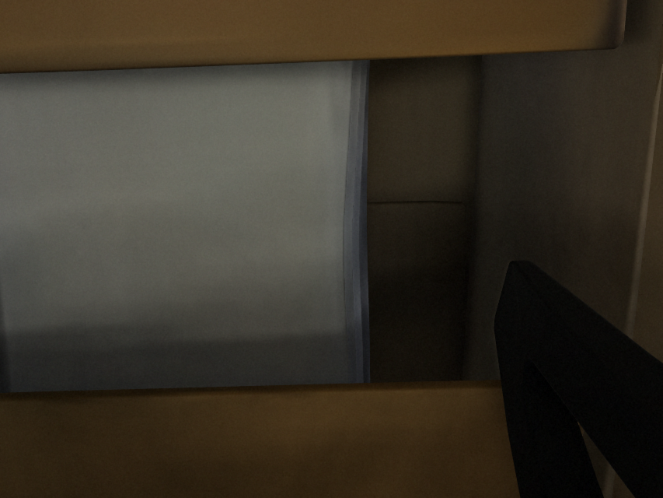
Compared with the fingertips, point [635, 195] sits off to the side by 7.0 cm to the right.
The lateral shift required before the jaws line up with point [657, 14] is 6.9 cm to the right.
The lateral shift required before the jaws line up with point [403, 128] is 4.7 cm to the right.
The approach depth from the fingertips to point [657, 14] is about 3.6 cm.
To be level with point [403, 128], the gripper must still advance 12.1 cm.
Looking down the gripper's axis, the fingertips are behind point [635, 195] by 2.4 cm.
